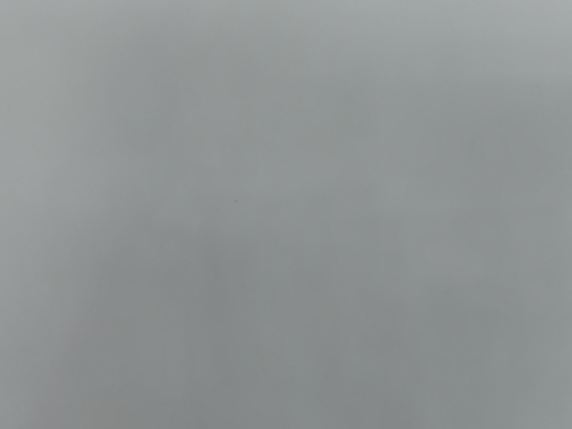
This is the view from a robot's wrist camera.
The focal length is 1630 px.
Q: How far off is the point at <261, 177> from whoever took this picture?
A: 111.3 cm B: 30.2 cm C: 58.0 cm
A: B
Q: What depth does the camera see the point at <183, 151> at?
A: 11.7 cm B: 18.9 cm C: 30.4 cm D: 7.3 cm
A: C
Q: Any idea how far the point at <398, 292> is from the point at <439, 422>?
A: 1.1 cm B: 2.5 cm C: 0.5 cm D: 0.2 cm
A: B
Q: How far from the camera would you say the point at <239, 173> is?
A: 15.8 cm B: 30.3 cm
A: B
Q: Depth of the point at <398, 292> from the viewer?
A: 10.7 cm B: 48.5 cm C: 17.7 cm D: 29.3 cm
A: D
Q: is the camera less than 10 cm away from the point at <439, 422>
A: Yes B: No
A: B
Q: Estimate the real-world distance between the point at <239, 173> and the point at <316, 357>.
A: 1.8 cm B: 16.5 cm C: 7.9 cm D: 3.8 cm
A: D
